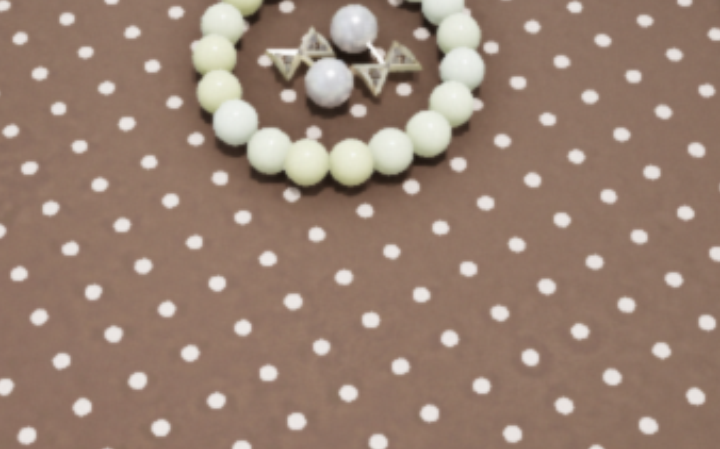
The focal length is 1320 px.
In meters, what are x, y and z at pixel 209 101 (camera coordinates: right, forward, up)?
(-0.034, 0.301, 0.028)

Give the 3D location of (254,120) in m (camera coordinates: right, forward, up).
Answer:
(-0.024, 0.298, 0.024)

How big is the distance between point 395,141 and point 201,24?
2.30 inches

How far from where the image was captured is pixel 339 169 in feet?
0.957

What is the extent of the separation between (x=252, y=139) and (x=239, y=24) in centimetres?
3.5

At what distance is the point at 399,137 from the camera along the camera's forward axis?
293mm

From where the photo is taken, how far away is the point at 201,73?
1.016ft

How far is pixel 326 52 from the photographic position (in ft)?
1.028

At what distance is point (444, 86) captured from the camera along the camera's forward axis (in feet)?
0.992

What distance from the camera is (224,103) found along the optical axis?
0.299 meters

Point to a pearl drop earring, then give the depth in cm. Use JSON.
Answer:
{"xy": [344, 28], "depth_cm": 31.1}

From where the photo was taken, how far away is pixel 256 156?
29.3cm

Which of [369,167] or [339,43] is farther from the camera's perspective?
[339,43]

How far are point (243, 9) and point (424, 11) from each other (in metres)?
0.043

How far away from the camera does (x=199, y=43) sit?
308 mm

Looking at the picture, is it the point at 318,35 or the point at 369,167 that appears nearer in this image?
the point at 369,167
